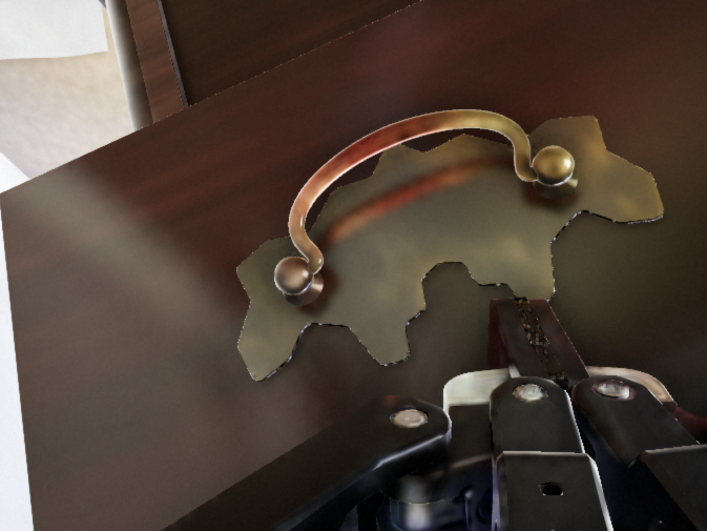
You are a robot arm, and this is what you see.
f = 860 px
closer one (point (x=553, y=260), point (x=113, y=223)): point (x=553, y=260)
point (x=681, y=490) z distance from camera (centimeters): 9.5
point (x=328, y=350) range from camera (centimeters): 19.1
point (x=517, y=120) depth from viewpoint (centimeters): 20.3
point (x=207, y=230) camera distance (centimeters): 21.5
point-to-point distance point (x=517, y=120)–point (x=113, y=223) (centimeters): 10.7
point (x=260, y=96) distance to camera (centimeters): 22.9
